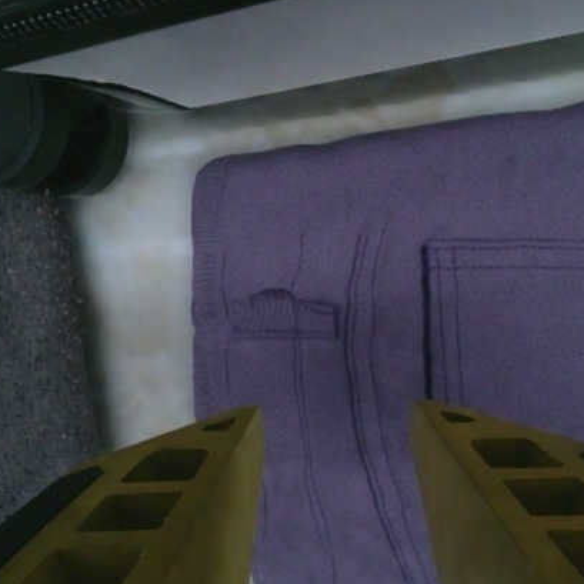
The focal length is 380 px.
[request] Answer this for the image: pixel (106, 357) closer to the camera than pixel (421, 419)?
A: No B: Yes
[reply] A
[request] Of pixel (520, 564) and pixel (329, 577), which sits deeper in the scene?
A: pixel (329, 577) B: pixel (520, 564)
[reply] A
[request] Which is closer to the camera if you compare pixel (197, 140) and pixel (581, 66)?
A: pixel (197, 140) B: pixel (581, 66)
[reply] B
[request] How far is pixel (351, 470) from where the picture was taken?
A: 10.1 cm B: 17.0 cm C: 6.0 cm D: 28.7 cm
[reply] B
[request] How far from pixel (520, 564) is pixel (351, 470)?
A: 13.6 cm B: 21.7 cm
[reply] A
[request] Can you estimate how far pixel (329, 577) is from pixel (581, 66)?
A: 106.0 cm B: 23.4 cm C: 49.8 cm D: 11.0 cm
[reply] B
